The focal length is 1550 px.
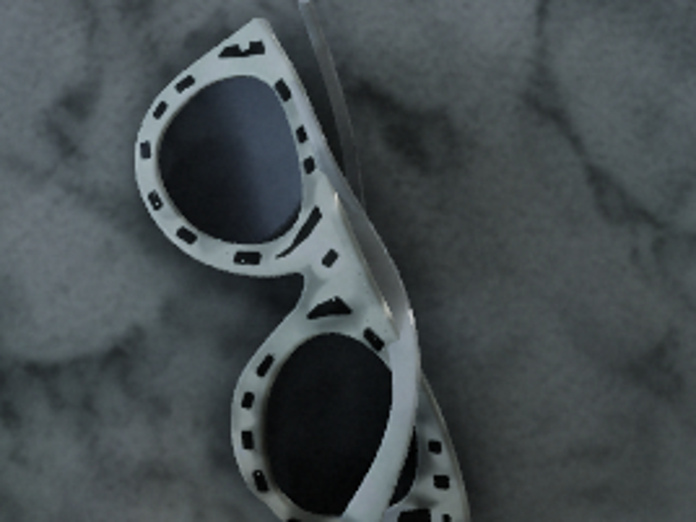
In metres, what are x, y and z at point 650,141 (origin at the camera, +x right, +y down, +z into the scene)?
(0.070, -0.028, 0.361)

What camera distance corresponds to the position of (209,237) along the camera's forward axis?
1.103ft

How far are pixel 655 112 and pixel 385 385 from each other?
0.096m

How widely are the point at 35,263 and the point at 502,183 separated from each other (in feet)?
0.355

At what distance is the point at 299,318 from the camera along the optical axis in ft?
1.069

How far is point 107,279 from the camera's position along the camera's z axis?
0.347 meters

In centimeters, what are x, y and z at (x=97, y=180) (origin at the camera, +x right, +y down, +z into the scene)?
(-5.8, -1.8, 35.3)

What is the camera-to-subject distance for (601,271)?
13.87 inches

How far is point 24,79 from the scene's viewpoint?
0.358 metres

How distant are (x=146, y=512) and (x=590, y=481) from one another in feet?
0.316

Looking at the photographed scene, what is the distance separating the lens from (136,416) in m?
0.339

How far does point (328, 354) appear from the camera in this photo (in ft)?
1.070

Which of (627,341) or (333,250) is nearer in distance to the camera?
(333,250)

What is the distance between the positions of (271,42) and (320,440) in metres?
0.088

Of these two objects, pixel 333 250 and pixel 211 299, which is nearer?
pixel 333 250

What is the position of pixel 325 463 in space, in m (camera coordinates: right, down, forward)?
(-0.005, 0.043, 0.331)

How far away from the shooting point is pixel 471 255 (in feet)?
1.154

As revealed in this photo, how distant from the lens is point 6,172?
0.352 m

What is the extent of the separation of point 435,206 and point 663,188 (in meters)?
0.053

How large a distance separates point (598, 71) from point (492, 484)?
0.100 metres

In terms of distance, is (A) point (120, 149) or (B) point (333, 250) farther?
(A) point (120, 149)
